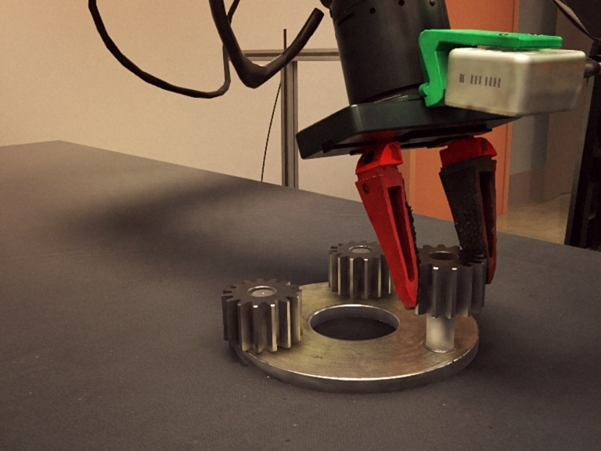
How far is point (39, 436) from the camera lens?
0.284 metres

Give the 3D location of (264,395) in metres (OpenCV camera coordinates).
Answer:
(-0.017, 0.080, 0.313)

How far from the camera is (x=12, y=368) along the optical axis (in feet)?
1.137

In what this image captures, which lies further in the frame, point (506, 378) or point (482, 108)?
point (506, 378)

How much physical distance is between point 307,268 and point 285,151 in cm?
113.4

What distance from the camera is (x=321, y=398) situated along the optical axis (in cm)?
30.9

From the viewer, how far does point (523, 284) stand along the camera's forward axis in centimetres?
45.2

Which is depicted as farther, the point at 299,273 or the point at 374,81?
the point at 299,273

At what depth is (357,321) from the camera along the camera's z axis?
39.7 centimetres

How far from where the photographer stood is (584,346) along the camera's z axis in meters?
0.357

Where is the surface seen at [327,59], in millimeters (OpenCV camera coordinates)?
(64, -391, 1565)

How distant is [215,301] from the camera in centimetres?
43.3

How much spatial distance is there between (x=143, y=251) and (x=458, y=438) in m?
0.341

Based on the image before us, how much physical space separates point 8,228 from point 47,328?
0.902ft

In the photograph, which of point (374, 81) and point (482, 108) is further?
point (374, 81)

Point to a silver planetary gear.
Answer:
(376, 278)

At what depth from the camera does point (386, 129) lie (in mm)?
292

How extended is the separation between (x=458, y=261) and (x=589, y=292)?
0.534 ft
